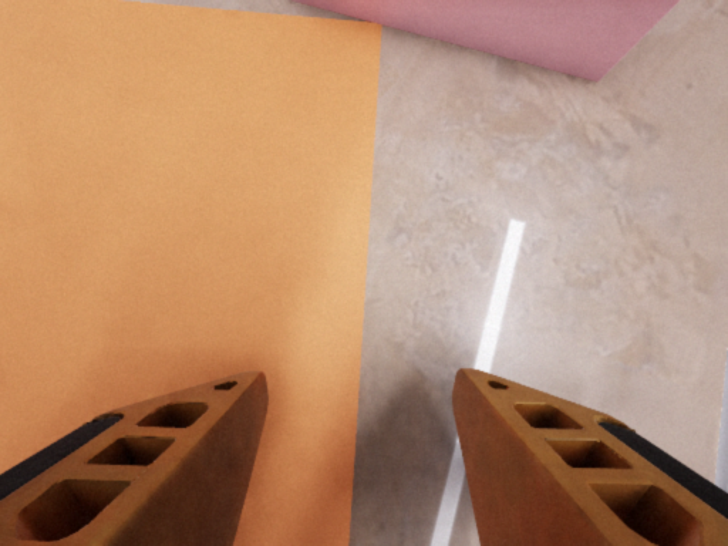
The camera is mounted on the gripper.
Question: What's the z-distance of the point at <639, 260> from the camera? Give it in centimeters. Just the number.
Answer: 12.0

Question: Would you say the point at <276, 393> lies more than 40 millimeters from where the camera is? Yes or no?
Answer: Yes

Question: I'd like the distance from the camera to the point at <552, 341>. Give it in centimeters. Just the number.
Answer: 11.4

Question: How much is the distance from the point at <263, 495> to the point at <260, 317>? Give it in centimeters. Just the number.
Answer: 5.8

